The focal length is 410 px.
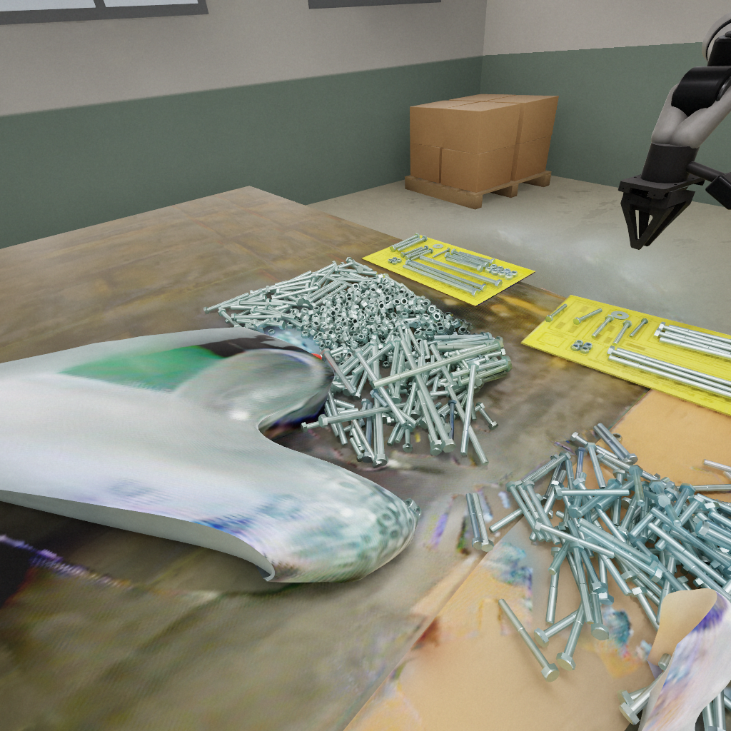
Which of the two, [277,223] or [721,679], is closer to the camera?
[721,679]

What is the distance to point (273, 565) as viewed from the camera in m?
0.386

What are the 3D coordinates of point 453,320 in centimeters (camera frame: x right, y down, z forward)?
(17.6, -8.9, 81.0)

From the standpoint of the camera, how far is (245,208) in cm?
157.6

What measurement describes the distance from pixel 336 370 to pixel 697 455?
510mm

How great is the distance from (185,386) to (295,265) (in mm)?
587

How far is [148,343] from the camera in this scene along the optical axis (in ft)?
2.244

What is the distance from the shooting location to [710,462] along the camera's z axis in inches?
19.44

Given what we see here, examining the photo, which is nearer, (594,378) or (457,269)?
(594,378)

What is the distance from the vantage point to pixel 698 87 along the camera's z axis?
0.511 m

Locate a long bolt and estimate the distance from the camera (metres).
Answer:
(639, 355), 0.665 metres

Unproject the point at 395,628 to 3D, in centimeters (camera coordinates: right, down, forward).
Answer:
(2.9, 25.6, 39.6)

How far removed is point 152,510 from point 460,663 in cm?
33.4

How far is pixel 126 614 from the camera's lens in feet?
1.398

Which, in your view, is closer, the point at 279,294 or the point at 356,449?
the point at 356,449

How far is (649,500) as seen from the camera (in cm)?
44.9

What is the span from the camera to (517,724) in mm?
331

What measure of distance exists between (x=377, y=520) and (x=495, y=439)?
249mm
